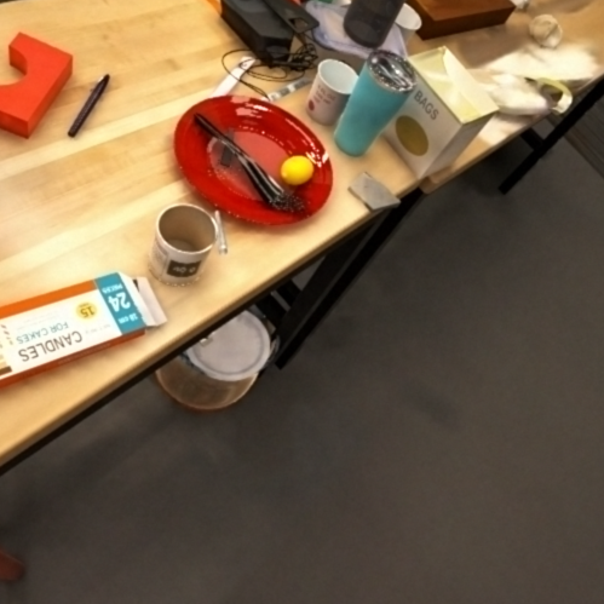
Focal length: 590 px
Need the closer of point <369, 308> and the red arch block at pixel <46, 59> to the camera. The red arch block at pixel <46, 59>.
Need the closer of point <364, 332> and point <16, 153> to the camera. Point <16, 153>.
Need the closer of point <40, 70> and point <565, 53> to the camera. Point <40, 70>.
